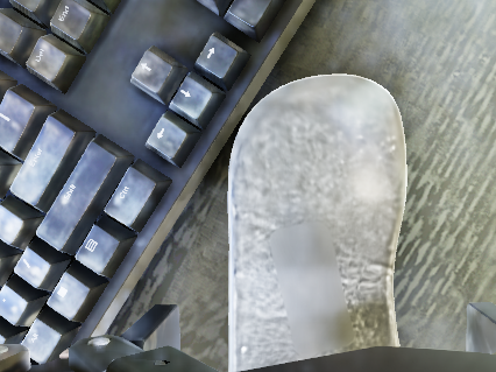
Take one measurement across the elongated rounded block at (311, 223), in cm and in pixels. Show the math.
Real size ≈ 6.7 cm
Opposite edges: (228, 223), (401, 223)
Size in the image = 401 − 228 = 173 px
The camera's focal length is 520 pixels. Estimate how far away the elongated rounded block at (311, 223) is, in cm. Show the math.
Depth = focal length × real size / size in the image = 520 × 6.7 / 173 = 20.1 cm
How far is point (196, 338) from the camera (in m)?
0.251
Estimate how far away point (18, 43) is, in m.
0.208
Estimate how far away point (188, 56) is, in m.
0.219
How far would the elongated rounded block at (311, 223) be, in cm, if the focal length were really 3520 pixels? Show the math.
Depth = focal length × real size / size in the image = 3520 × 6.7 / 173 = 136.3 cm
